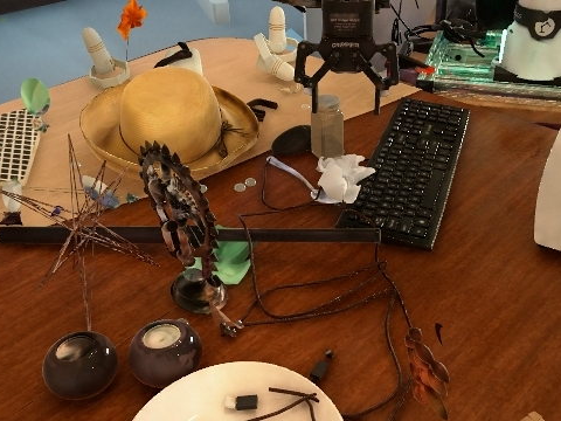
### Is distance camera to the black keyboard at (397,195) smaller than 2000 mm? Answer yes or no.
yes

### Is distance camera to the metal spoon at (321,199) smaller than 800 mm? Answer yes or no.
no

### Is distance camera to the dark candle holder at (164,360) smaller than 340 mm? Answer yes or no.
no

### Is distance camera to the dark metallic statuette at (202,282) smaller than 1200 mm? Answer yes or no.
yes

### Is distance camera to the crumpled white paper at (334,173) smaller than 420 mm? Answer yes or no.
no

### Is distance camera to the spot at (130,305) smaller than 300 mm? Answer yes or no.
no

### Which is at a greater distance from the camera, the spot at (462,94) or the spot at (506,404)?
That would be the spot at (462,94).

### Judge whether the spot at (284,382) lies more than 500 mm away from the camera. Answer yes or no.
yes

